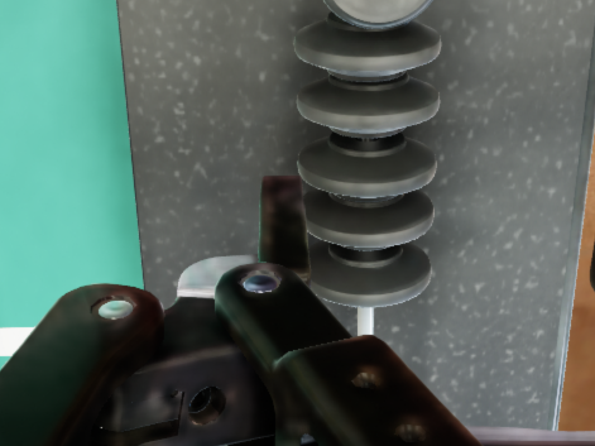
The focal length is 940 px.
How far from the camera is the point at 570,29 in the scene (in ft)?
0.731

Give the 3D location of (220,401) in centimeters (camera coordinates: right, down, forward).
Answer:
(-1.0, 2.3, 12.4)

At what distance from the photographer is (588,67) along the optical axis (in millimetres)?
227

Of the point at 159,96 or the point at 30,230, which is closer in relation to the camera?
the point at 159,96

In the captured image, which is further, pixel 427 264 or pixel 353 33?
pixel 427 264

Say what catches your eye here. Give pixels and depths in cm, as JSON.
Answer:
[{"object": "dark grey disc", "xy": [340, 172], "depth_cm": 20.2}]

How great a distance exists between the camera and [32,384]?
10.2cm

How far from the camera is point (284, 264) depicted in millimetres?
134

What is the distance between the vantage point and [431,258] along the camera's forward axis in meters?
0.248

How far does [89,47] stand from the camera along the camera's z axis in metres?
0.336

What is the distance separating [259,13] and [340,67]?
37 mm

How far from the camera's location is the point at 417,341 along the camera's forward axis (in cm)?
25.9

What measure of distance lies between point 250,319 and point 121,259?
0.268 meters

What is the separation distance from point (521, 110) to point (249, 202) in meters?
0.071

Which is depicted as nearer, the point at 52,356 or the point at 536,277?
the point at 52,356

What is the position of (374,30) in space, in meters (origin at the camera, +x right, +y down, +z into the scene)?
(0.016, -0.040, 0.192)

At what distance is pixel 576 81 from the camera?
228 millimetres

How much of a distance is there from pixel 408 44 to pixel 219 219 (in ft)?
0.244
